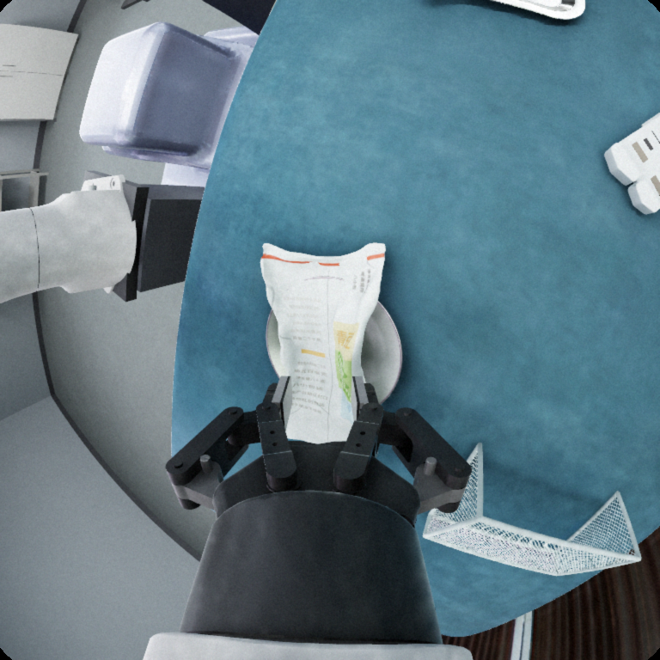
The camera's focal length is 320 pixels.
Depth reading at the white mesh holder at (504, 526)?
Estimated at 16.9 cm.
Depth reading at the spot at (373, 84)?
Estimated at 20.7 cm.
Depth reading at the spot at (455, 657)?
Estimated at 3.6 cm.
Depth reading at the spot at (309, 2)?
Estimated at 19.3 cm.
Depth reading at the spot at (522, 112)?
Estimated at 16.8 cm.
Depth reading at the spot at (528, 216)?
Estimated at 19.3 cm.
